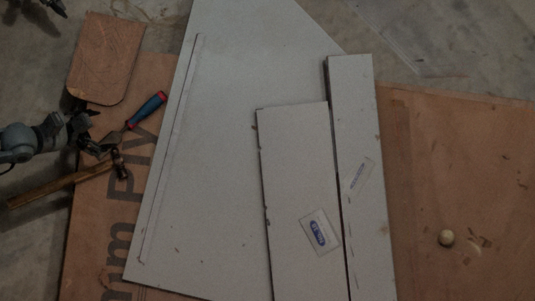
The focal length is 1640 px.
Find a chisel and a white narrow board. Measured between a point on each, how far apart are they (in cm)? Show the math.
Chisel: pixel (139, 117), depth ~ 449.0 cm
White narrow board: pixel (360, 228), depth ~ 440.9 cm
Offset across the image ~ 66.8 cm
Depth offset = 449.0 - 440.9 = 8.1 cm
Total distance = sqrt(offset across the image**2 + depth offset**2) = sqrt(66.8**2 + 8.1**2) = 67.3 cm
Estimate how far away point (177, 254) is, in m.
4.419
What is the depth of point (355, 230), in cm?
440.8
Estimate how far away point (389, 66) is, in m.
4.717
